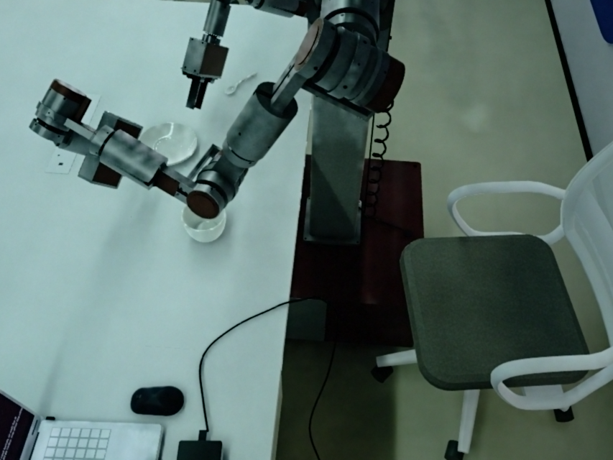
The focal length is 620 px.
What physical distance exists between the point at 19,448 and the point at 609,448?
1634 millimetres

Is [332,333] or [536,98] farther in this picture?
[536,98]

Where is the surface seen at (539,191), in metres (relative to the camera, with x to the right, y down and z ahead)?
(0.643, -0.106, 1.708)

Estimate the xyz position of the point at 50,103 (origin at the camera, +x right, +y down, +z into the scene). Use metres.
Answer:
(-0.469, -0.232, 1.158)

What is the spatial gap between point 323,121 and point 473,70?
65.39 inches

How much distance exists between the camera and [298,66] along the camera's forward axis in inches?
38.71

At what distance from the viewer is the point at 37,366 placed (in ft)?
4.047

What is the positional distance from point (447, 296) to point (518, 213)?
2.889 ft

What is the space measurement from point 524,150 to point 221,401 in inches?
75.37

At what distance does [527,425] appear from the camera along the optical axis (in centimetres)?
190.6

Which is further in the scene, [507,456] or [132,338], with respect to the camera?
[507,456]

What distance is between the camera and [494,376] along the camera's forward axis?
142.2cm

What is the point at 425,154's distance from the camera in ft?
8.527

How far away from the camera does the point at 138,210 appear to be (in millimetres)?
1472

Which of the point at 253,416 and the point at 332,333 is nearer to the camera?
the point at 253,416

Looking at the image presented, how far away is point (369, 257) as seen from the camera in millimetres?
1898

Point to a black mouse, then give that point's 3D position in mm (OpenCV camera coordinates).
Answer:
(164, 401), at (-262, 316, 1159)

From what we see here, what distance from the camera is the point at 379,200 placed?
6.681ft
